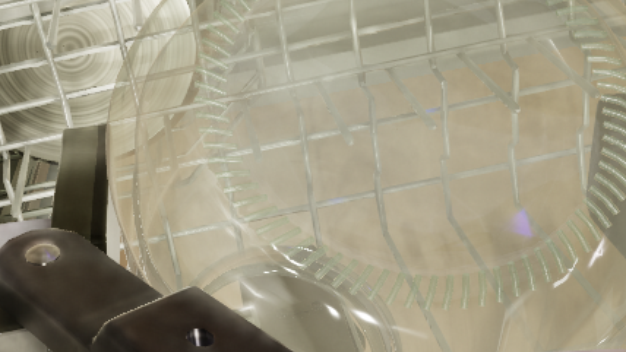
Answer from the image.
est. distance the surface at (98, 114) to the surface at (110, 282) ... 673 mm
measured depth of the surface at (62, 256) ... 115 mm
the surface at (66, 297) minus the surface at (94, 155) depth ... -36 mm
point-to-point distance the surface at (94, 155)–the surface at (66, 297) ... 39 mm
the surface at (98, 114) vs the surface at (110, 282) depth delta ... 656 mm
